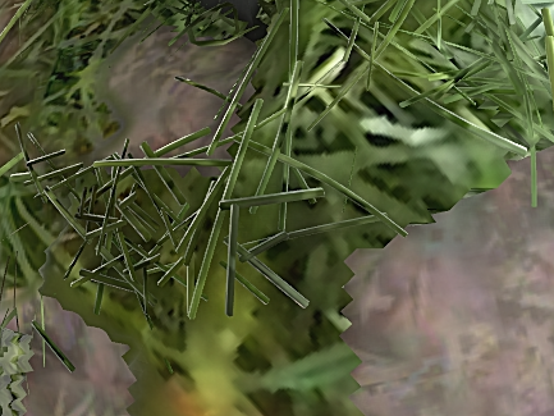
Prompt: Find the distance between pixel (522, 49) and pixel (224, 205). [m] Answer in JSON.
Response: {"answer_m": 0.193}

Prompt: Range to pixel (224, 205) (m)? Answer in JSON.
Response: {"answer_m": 0.226}

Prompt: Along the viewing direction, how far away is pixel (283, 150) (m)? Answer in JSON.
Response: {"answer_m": 0.257}

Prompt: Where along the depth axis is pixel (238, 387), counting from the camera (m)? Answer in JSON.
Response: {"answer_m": 0.255}

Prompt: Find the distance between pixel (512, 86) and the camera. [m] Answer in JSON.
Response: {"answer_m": 0.234}

